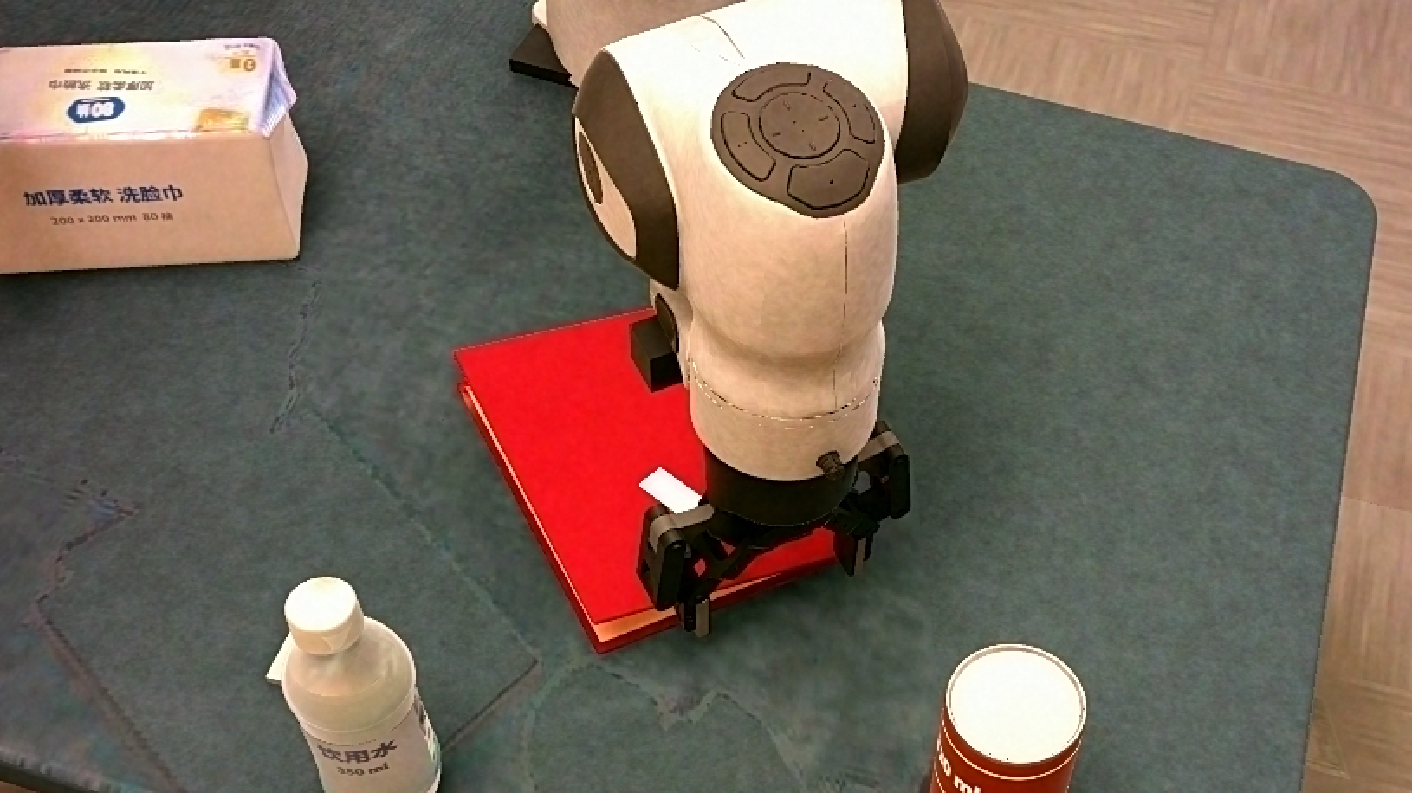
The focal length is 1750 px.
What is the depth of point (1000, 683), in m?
0.81
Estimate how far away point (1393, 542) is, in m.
1.98
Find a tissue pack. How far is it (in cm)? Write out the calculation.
Location: (213, 116)
Edges: (146, 41), (156, 264)
Size in pixels = √((156 - 146)² + (264 - 41)²) = 223 px
Physical size ≈ 13.5 cm
Distance from the camera = focal length × physical size / size in pixels = 1750 × 13.5 / 223 = 105.9 cm
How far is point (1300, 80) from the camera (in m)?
2.49
